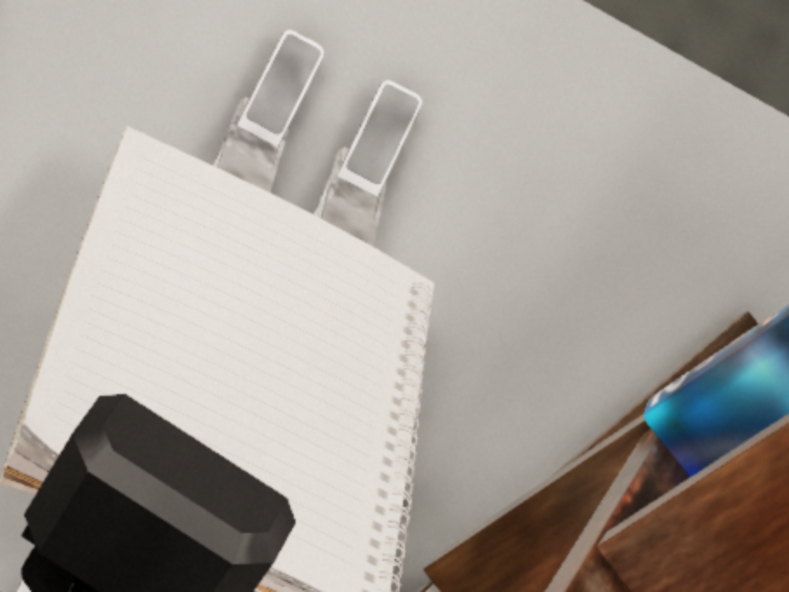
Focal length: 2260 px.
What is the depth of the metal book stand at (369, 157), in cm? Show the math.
True size ≈ 2.3 cm
Opposite edges: (342, 147), (392, 167)
Size in the image = √((392 − 342)² + (167 − 147)²) = 54 px
Distance from the camera = focal length × true size ÷ size in the image = 2260 × 2.3 ÷ 54 = 96.3 cm
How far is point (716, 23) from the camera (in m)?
1.935
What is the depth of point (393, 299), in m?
0.839
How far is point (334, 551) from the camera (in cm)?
72.3
